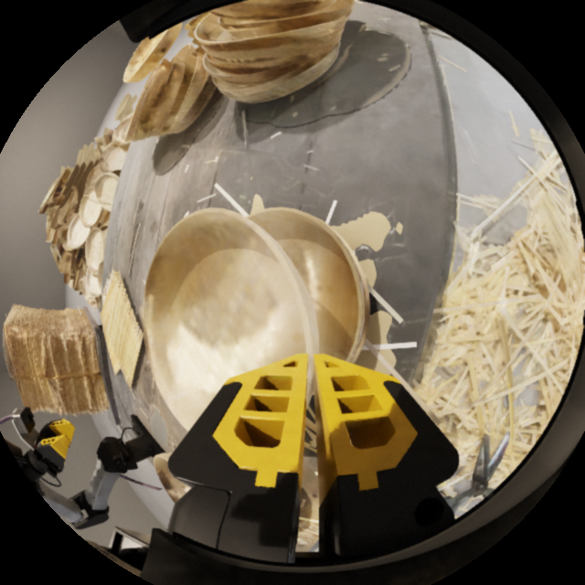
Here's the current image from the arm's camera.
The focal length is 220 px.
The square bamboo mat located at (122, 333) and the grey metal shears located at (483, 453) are 0.692 m apart.
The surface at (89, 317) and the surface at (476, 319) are 1.109 m apart.
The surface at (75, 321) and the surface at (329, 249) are 0.965 m apart.
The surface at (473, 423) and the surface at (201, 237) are 0.348 m apart.
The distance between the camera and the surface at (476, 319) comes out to 0.178 m.
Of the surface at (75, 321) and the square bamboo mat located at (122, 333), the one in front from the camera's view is the square bamboo mat located at (122, 333).
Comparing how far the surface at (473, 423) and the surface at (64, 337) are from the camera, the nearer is the surface at (473, 423).
